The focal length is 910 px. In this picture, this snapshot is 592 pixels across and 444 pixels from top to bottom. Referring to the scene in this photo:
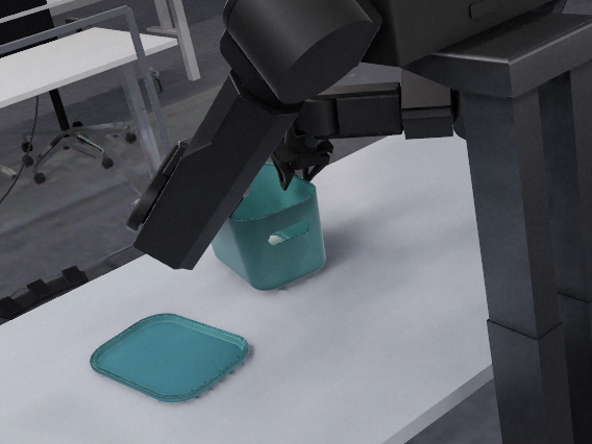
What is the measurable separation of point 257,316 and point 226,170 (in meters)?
0.538

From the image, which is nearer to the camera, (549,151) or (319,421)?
(549,151)

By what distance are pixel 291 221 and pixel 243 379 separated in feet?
1.001

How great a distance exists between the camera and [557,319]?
1047 mm

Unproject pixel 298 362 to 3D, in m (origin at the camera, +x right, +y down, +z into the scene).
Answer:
(0.004, 0.210, 1.370)

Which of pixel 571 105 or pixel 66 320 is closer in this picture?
pixel 571 105

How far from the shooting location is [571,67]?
3.097 feet

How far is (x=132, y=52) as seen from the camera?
342.7 centimetres

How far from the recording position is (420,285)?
59.23 inches

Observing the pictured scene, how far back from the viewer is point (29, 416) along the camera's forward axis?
54.38 inches

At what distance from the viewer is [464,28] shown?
38.38 inches

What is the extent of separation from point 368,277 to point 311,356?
0.237 meters

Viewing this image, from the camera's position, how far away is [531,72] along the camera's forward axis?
906mm

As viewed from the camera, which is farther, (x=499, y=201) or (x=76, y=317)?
(x=76, y=317)

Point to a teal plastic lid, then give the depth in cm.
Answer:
[179,348], 146.8 cm

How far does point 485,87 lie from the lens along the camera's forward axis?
3.020ft

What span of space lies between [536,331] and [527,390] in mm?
90

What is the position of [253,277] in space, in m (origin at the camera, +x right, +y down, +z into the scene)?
(-0.073, 0.096, 1.571)
